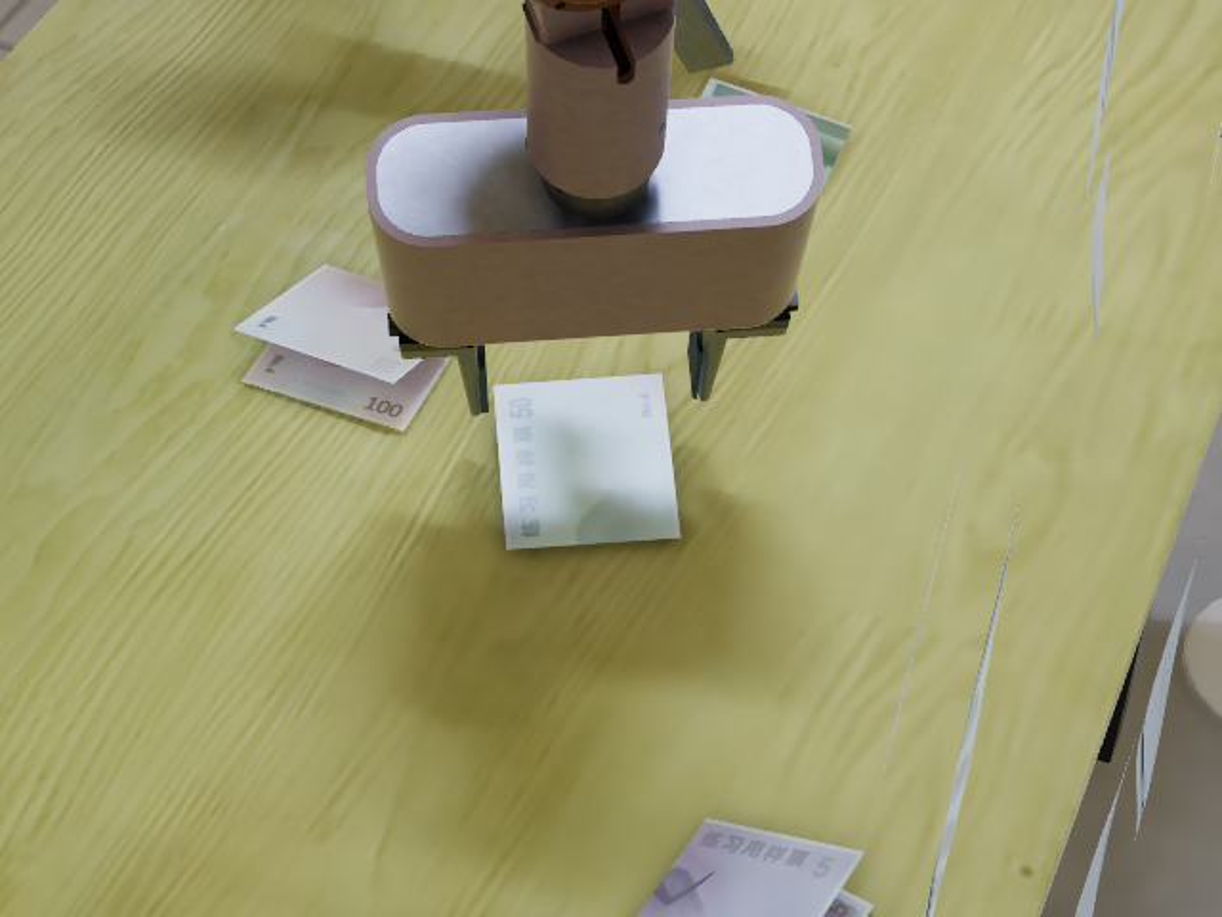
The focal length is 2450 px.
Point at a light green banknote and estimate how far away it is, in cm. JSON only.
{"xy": [617, 446], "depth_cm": 96.9}
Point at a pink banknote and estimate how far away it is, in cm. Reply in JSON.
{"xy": [346, 341], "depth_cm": 99.8}
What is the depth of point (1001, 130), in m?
1.116
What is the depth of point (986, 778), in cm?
87.8
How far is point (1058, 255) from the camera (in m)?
1.060
